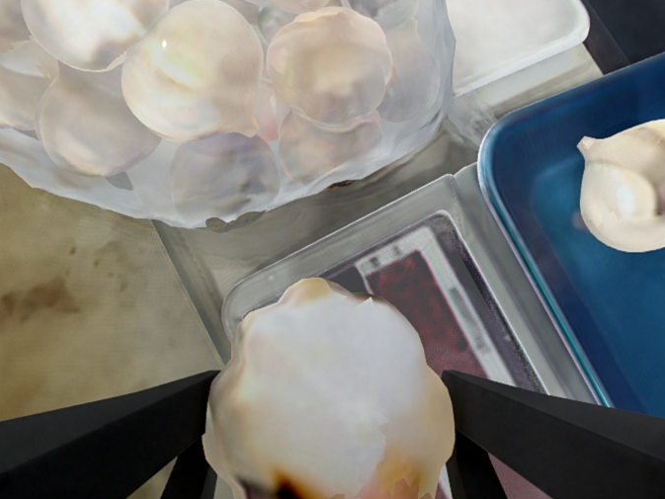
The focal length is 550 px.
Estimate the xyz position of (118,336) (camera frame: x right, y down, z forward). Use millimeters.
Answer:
(-89, 36, 228)

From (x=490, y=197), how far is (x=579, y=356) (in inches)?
2.26

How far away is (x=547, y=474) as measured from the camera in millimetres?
66

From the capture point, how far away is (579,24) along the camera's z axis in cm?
31.2

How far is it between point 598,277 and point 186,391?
0.169 meters

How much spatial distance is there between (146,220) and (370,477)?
185mm

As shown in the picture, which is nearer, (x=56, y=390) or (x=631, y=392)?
(x=631, y=392)

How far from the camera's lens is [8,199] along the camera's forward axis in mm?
230

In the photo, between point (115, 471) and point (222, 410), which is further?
point (222, 410)

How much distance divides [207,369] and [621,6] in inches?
15.11

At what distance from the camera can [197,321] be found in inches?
9.37

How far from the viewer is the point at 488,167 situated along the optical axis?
18.6 cm

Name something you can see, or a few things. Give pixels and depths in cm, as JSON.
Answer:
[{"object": "bulb", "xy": [309, 429], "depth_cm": 8.8}]

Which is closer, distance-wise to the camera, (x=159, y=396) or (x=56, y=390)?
(x=159, y=396)

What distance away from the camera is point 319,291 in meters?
0.103

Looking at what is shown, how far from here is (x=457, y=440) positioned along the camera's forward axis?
0.341ft

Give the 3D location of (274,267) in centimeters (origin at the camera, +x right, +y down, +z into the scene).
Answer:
(-2.4, 0.7, 22.7)

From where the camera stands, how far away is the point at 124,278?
0.770ft
